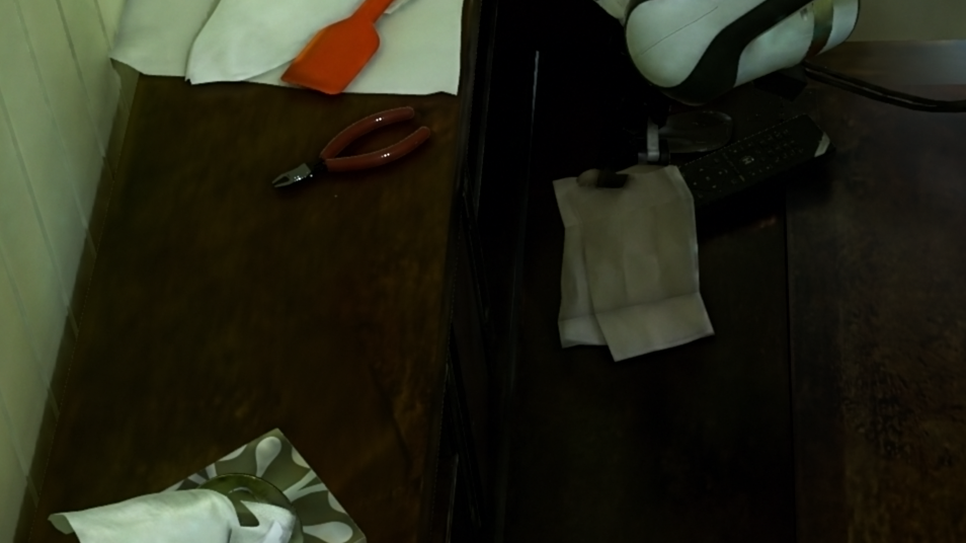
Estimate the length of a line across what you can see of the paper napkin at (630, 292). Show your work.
True size ~ 13.8 cm
Endpoints: (614, 188), (640, 354)
Size in pixels = sqrt((640 - 614)**2 + (354 - 188)**2) = 168 px
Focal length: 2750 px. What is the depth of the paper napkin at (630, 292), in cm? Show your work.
Depth = focal length * true size / size in pixels = 2750 * 13.8 / 168 = 225.9 cm
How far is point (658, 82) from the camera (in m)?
1.938
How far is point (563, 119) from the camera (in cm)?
248.0
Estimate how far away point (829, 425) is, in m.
2.159
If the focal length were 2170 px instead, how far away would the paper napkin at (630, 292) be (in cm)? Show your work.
Depth = focal length * true size / size in pixels = 2170 * 13.8 / 168 = 178.2 cm
